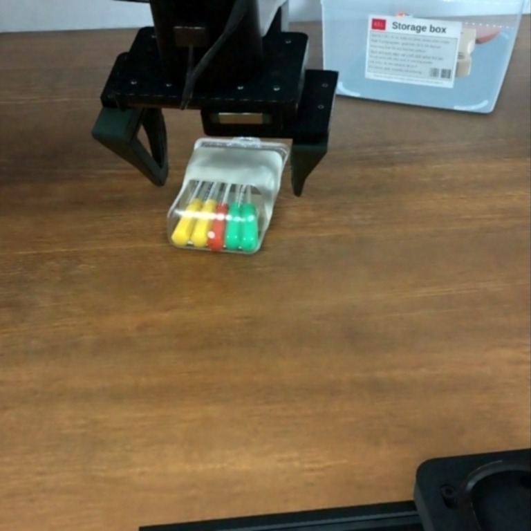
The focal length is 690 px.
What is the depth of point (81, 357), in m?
0.360
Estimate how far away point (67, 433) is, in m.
0.317
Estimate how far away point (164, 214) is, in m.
0.481
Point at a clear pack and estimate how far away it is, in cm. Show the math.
Position in the image: (244, 169)
Edges: (183, 182), (273, 207)
Size in the image = √((273 − 183)² + (207 − 182)²) = 93 px
Physical size ≈ 6.2 cm
Distance from the camera = focal length × physical size ÷ size in the image = 690 × 6.2 ÷ 93 = 46.0 cm
